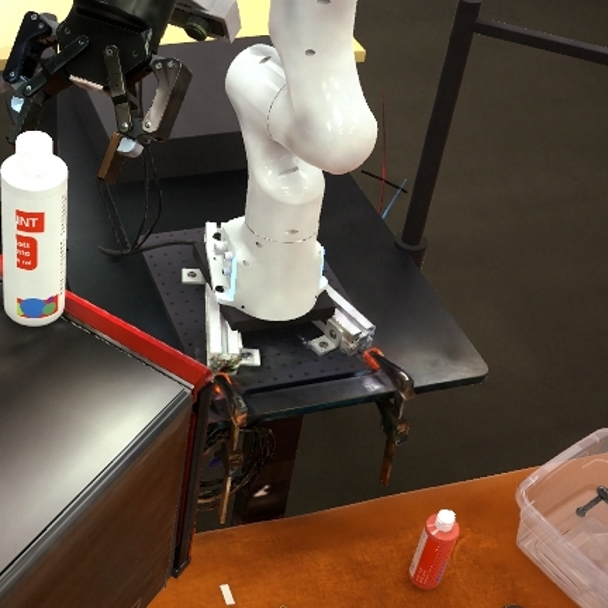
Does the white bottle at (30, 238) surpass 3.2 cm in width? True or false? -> true
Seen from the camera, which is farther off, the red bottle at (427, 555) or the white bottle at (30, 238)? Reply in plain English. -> The red bottle is further.
